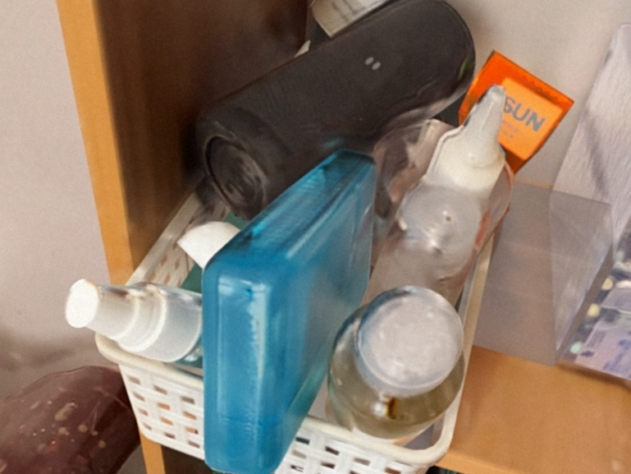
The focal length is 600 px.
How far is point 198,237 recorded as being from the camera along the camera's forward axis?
0.26 m

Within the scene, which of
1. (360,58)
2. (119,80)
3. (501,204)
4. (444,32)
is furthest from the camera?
(444,32)

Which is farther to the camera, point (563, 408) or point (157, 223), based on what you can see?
point (563, 408)

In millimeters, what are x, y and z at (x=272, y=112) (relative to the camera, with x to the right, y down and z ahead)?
(-19, -52, 263)

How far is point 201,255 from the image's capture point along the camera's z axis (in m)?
0.25

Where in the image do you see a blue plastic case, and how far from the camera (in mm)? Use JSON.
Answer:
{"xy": [276, 281], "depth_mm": 148}

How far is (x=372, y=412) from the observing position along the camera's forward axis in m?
0.17

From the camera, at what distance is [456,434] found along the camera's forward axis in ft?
0.90

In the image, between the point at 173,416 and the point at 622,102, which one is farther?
the point at 622,102

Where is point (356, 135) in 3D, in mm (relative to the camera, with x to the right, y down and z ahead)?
(19, -46, 285)

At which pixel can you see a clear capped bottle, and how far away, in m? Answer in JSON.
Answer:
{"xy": [450, 205], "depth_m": 0.207}

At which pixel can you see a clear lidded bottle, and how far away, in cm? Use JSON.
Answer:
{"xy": [407, 336], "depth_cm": 15.0}

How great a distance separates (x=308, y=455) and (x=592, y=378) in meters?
0.17

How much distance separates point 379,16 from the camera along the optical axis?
0.31 metres

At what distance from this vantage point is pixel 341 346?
0.17m

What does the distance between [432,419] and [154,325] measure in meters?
0.09

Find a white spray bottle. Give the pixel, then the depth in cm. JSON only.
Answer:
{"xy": [148, 313], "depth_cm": 18.9}

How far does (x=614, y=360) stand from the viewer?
0.31 m

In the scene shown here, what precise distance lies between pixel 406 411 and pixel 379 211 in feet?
0.40

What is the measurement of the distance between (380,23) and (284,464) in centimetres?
21.4

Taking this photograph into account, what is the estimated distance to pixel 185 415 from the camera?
23.1 cm
